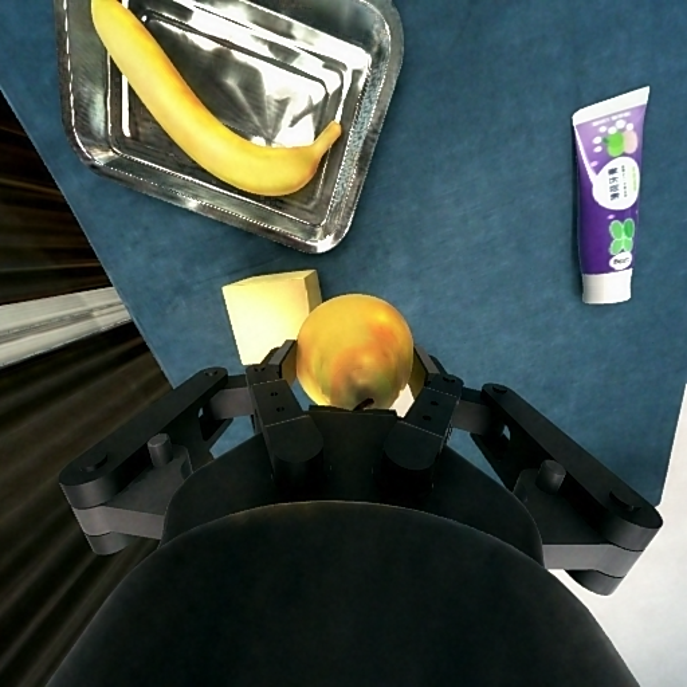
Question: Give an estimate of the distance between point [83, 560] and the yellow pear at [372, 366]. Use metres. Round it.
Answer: 0.40m

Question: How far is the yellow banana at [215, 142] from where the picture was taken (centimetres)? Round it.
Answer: 20cm

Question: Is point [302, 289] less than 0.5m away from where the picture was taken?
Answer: yes

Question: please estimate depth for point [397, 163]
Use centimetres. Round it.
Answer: 23cm

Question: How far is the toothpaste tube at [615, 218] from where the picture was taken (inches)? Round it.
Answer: 8in

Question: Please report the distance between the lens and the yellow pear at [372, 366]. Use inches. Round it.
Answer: 4in

